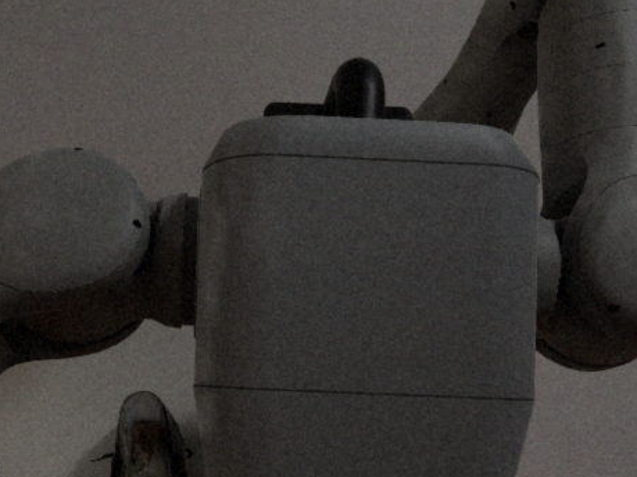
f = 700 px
Question: I want to know how far the spot at pixel (x=281, y=246) is from the camera. In mm, please. Return JSON.
Answer: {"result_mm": 406}

Question: nearer the camera? the rusty putty knife @ (x=140, y=443) or the spot at pixel (x=493, y=264)
Return JSON.
Answer: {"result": "spot at pixel (x=493, y=264)"}

Question: Looking at this photo, what's the depth of the spot at pixel (x=444, y=125)? In mm, please. Return JSON.
Answer: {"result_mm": 446}

Question: Estimate the camera's range to the spot at pixel (x=235, y=146). In mm, please. Return JSON.
Answer: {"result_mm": 426}

